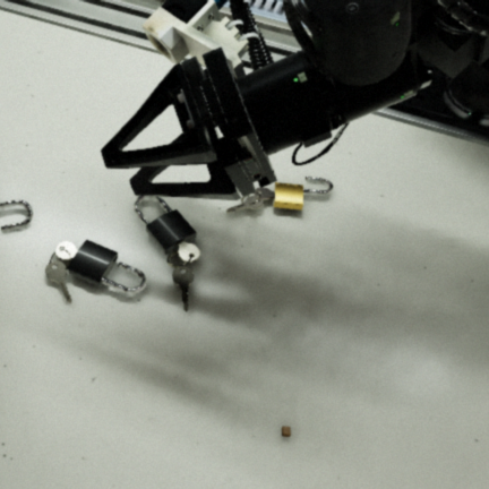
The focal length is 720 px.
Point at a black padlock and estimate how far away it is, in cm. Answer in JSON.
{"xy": [91, 267], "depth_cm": 56.9}
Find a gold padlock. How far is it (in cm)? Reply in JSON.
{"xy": [292, 196], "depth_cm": 60.6}
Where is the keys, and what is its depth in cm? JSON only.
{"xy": [59, 274], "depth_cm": 57.5}
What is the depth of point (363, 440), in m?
0.504
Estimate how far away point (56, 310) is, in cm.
56.4
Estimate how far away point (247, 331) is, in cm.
55.2
